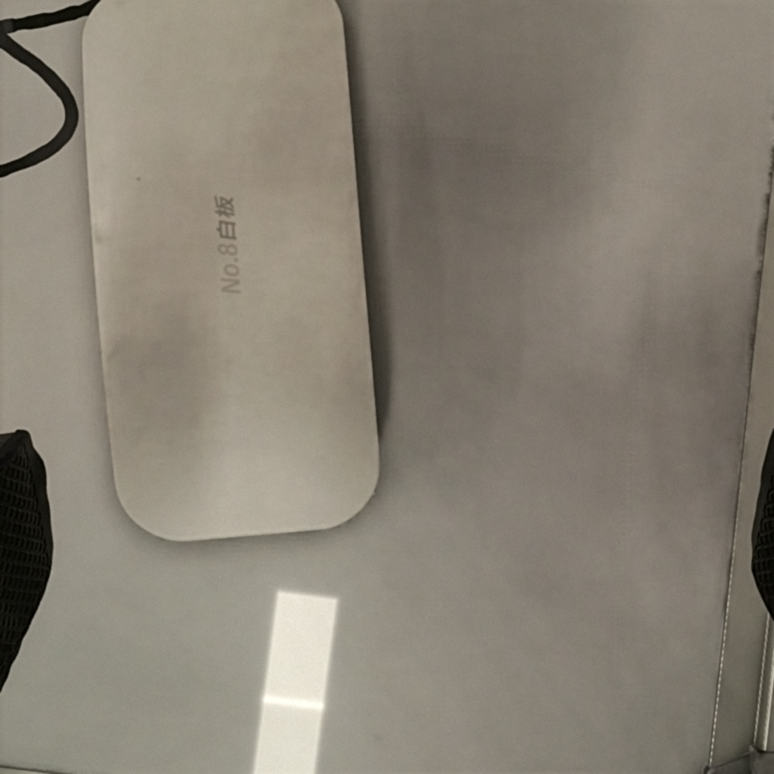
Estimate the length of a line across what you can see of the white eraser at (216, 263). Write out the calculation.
Actual span ~ 5.9 cm
Opposite edges: (94, 274), (361, 252)
Apparent span = sqrt((361 - 94)**2 + (274 - 252)**2) = 268 px
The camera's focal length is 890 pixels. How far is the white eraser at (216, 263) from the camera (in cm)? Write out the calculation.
Distance = focal length * actual span / apparent span = 890 * 5.9 / 268 = 19.6 cm
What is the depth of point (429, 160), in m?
0.23
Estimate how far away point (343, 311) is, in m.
0.20
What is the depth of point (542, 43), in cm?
23.0
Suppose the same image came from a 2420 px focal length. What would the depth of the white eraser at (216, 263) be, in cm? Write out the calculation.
Distance = focal length * actual span / apparent span = 2420 * 5.9 / 268 = 53.3 cm
